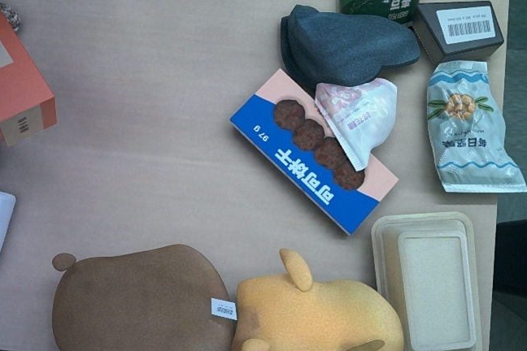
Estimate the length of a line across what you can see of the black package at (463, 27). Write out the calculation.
Actual size ≈ 9.9 cm
Edge pixels: (419, 37), (497, 21)
Apparent size = sqrt((497 - 419)^2 + (37 - 21)^2) = 80 px
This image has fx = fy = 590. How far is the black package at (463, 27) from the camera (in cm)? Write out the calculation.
Depth = focal length * actual size / apparent size = 590 * 9.9 / 80 = 73.0 cm
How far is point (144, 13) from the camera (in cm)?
80.6
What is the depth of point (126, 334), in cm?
65.8
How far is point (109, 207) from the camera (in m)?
0.774
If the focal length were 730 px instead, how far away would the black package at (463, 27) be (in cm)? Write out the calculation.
Depth = focal length * actual size / apparent size = 730 * 9.9 / 80 = 90.3 cm
